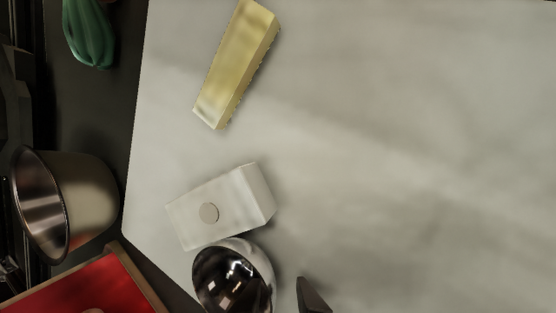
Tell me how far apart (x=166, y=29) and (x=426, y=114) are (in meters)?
0.19

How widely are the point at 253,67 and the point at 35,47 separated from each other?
342mm

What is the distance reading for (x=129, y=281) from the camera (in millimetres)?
190

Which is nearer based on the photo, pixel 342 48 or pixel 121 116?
pixel 342 48

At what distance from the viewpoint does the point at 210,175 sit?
0.445ft

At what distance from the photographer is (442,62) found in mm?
77

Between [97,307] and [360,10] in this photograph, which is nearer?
[360,10]

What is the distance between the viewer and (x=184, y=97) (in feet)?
0.45

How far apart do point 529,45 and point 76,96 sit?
15.36 inches

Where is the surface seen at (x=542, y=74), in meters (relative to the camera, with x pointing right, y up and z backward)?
(0.108, 0.033, -0.066)

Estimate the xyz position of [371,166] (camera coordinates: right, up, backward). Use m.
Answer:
(0.053, -0.006, -0.093)

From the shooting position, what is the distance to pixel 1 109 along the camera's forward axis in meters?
0.21

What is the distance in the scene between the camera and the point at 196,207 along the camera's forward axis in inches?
4.42

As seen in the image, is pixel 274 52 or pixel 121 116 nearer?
pixel 274 52

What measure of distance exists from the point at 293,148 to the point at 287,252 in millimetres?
76

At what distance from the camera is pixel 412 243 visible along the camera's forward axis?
90 mm

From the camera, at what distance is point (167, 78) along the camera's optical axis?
14.0cm
